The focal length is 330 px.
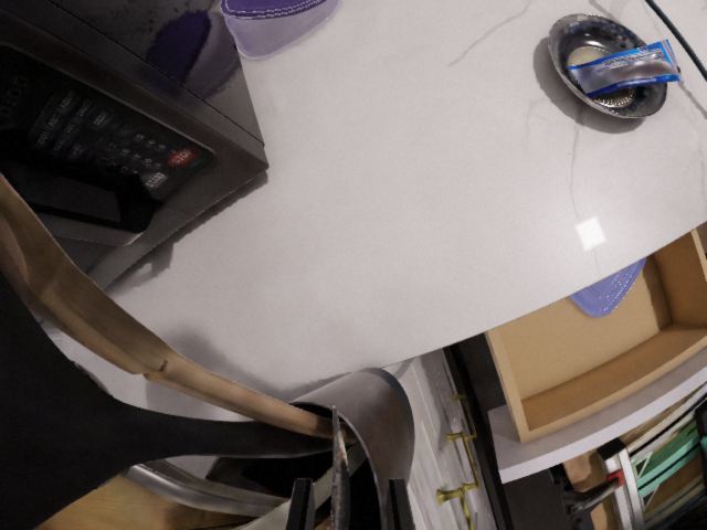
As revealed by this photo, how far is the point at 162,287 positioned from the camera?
0.376 m

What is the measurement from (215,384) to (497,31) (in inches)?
15.54

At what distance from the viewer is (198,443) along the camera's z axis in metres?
0.091

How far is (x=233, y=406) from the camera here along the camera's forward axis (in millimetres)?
116

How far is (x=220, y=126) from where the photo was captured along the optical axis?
0.778 ft

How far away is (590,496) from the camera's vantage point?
294 mm

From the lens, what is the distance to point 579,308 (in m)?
0.393

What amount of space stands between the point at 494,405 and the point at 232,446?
3.839ft

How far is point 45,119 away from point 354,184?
26.3 cm

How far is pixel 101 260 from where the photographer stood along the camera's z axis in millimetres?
318

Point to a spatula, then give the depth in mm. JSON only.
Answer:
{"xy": [338, 481], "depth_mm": 99}

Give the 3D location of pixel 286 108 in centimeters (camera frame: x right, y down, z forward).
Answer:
(-7.6, -17.7, 33.9)

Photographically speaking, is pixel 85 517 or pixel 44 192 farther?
pixel 44 192

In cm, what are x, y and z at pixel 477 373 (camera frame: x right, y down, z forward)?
(44.3, 38.8, 107.2)

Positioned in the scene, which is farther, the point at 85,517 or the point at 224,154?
the point at 224,154

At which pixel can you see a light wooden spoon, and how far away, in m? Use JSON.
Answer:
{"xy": [75, 295], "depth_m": 0.062}

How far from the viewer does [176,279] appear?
368mm

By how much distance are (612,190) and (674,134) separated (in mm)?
118

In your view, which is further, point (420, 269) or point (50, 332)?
point (50, 332)
